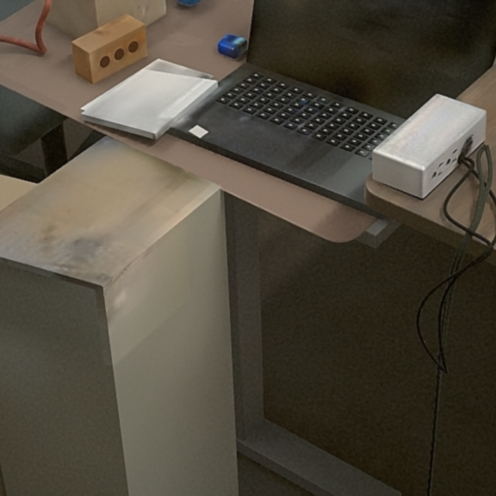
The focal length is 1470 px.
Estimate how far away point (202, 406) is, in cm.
212.6
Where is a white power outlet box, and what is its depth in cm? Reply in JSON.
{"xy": [442, 140], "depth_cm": 170.4}
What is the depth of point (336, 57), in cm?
203.3
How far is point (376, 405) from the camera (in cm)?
266.7
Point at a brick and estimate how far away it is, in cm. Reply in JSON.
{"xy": [111, 46], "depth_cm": 210.9}
